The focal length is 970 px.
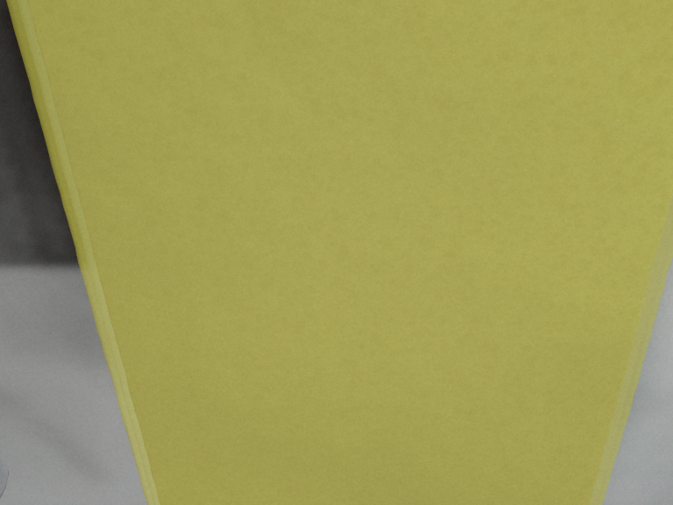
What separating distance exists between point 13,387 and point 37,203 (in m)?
0.05

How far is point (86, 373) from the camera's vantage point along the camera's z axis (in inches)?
7.13

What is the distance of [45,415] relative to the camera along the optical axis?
19.0cm

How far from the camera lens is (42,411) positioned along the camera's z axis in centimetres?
18.9

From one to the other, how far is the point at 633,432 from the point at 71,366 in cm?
10.8

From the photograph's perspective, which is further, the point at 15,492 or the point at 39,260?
the point at 15,492

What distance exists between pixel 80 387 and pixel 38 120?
0.06 meters

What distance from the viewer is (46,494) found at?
20.9cm

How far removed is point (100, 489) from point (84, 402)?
30 mm

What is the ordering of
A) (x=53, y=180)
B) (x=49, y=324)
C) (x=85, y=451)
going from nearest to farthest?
(x=53, y=180) → (x=49, y=324) → (x=85, y=451)

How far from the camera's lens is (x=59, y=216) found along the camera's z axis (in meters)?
0.15

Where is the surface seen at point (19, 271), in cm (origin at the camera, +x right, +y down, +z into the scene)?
(-5.2, 0.3, 16.3)

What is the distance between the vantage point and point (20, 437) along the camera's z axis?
0.20 meters

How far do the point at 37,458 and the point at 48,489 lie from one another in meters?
0.01

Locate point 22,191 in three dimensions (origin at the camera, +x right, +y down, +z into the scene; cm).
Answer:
(-4.8, -0.9, 15.1)

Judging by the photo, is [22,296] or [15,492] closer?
[22,296]

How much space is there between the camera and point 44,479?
0.20 meters

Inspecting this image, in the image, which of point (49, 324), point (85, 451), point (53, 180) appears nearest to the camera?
point (53, 180)

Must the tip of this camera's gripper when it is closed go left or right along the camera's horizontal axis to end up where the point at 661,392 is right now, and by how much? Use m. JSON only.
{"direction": "right", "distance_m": 0.059}

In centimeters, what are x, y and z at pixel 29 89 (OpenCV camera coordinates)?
(-4.3, -2.3, 13.8)

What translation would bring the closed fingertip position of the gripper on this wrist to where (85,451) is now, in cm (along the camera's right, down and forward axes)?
(-5.2, 1.6, 8.3)

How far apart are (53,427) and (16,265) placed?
0.04m

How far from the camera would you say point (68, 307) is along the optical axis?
16.9cm

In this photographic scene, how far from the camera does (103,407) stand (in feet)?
0.62

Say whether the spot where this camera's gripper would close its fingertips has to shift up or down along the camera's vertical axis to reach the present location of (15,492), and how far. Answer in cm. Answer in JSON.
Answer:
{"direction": "down", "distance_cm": 2.7}

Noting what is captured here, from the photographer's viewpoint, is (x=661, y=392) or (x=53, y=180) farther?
(x=661, y=392)

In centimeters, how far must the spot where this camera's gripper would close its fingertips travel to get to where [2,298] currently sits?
8.0
